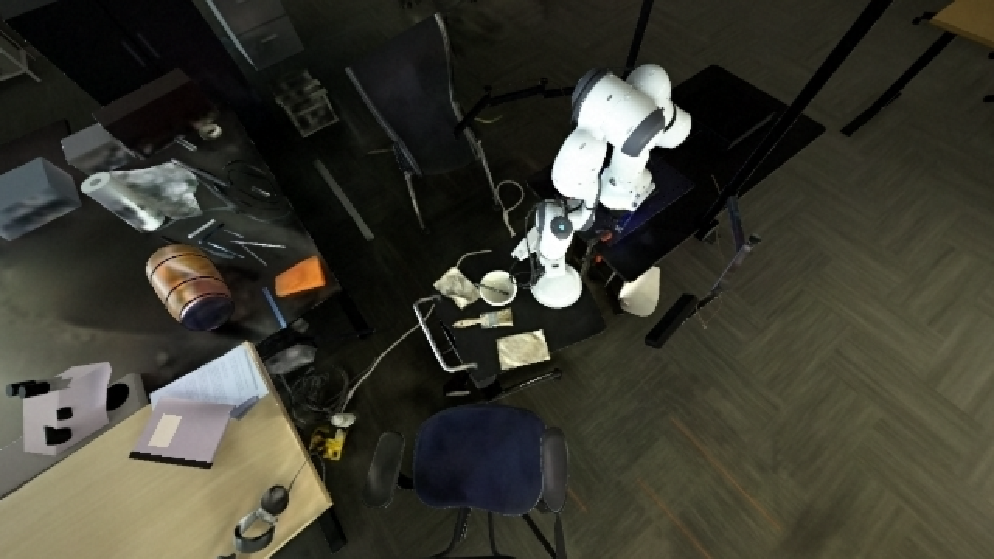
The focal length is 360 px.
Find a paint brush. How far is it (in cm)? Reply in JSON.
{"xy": [505, 320], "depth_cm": 126.8}
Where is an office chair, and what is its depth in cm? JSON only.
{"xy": [507, 449], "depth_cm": 128.2}
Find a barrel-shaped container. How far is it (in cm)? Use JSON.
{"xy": [190, 292], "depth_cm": 131.8}
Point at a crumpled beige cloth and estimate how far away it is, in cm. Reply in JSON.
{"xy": [451, 280], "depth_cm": 135.5}
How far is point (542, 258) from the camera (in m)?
1.149
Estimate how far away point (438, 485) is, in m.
1.236
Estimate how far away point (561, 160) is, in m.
0.840
